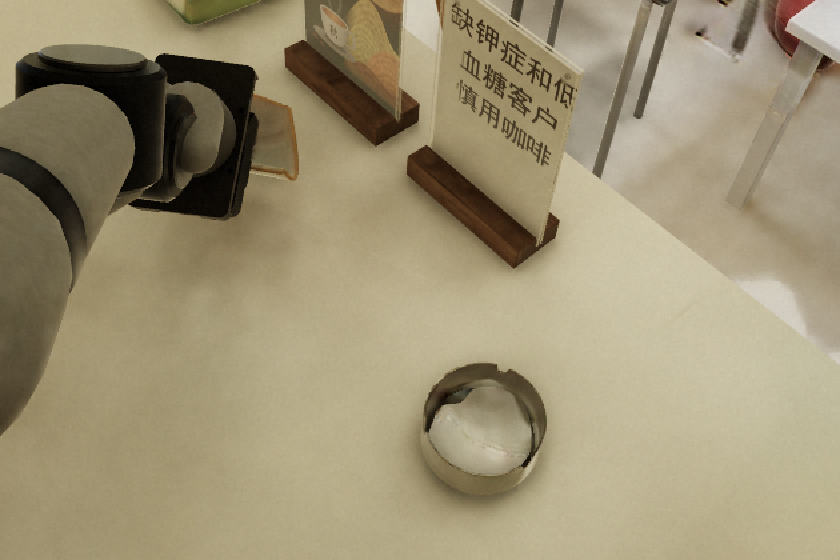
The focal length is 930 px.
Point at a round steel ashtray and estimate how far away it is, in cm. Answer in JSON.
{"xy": [468, 438], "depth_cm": 62.5}
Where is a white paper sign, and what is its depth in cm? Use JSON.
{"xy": [526, 95], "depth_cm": 65.3}
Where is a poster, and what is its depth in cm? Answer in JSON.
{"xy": [351, 32], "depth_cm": 78.5}
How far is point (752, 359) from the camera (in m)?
0.707
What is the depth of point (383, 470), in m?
0.612
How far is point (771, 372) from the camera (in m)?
0.701
